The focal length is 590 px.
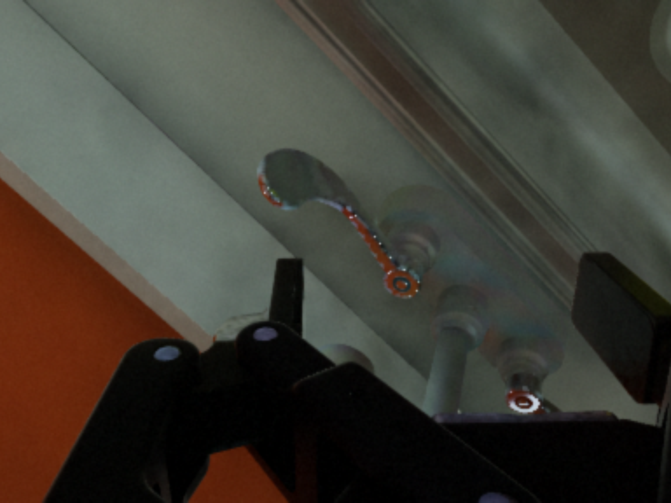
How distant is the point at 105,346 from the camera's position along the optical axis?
1.013ft

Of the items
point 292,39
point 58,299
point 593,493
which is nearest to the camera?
point 593,493

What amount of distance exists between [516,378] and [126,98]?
30.1cm

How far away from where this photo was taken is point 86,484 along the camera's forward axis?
0.255 feet

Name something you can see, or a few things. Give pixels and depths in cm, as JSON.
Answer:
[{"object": "faucet spout", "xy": [449, 372], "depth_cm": 31.3}, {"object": "faucet handle", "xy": [285, 179], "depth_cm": 27.1}]

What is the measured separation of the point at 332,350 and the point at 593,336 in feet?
0.288

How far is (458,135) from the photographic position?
0.337 metres

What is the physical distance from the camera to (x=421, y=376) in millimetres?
452

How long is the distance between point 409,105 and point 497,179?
2.57 inches

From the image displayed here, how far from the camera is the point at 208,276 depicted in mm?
358

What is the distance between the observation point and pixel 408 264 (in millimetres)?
321

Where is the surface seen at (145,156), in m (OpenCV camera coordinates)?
(-0.121, -0.061, 0.372)

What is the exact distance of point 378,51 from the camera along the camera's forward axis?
0.323 meters

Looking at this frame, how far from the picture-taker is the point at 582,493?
3.23 inches

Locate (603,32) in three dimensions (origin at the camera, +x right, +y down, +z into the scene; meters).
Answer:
(0.171, -0.140, 0.392)

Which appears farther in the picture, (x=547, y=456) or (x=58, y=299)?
(x=58, y=299)

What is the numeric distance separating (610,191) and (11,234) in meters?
0.382

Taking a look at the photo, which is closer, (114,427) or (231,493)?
(114,427)
